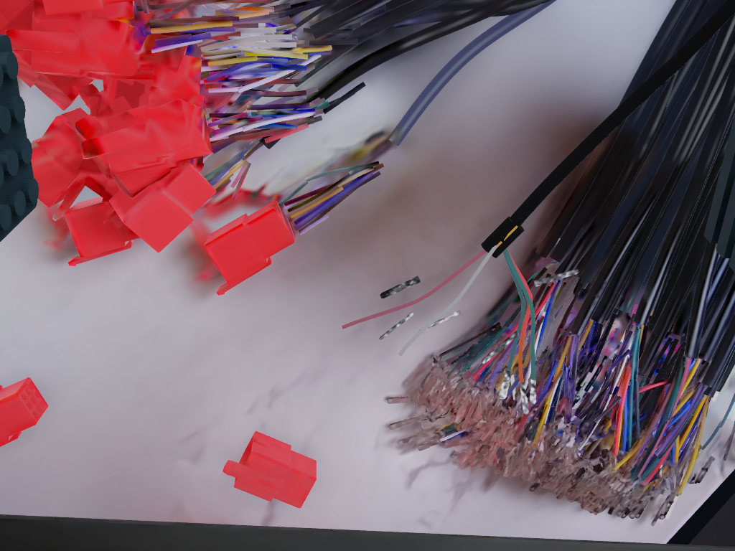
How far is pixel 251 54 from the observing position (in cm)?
25.8

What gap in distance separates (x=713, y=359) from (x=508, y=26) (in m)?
0.147

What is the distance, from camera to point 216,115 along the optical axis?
25.5cm

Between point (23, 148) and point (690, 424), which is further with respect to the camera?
point (690, 424)

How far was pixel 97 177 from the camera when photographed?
0.876 feet

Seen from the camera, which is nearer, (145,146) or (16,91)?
(16,91)

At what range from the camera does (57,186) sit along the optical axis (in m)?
0.266

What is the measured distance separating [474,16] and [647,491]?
0.206m

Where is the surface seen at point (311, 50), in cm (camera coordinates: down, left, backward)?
(-7.4, 1.8, -26.2)

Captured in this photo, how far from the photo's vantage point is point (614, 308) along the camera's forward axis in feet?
0.982

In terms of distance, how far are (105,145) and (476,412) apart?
0.559ft

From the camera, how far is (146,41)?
0.814ft

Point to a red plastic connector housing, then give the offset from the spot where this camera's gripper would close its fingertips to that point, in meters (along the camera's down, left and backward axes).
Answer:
(280, 478), offset (0.103, 0.036, -0.199)

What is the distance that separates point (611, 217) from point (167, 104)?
0.162 meters

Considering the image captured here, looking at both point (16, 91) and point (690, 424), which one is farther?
point (690, 424)

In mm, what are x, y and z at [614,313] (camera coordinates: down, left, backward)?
(14, -93, -300)

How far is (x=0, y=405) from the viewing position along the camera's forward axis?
0.966ft

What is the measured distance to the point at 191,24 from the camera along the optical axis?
24.3cm

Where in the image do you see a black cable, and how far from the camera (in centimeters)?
(596, 137), 26.8 centimeters
